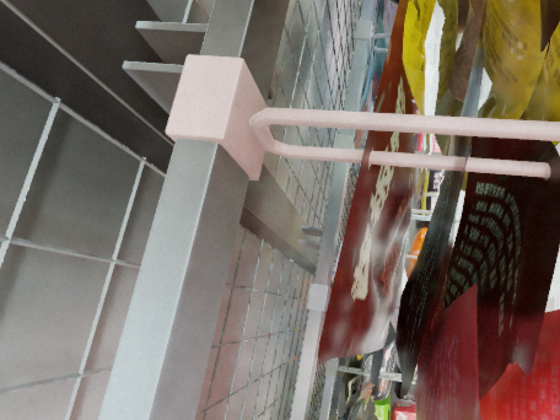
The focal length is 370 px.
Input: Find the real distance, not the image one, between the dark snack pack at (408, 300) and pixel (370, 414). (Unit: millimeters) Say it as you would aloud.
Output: Three hundred eighty-five millimetres.
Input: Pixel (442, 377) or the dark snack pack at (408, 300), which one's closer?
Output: Pixel (442, 377).
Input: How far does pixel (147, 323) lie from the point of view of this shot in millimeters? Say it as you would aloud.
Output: One hundred three millimetres.
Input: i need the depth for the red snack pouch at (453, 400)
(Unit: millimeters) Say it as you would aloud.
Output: One hundred thirty-four millimetres.
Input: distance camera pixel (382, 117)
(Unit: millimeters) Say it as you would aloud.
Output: One hundred eight millimetres.
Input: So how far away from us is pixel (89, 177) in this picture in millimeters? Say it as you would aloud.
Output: One hundred sixty-three millimetres.
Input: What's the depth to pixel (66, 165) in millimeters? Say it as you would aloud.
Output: One hundred fifty-two millimetres.
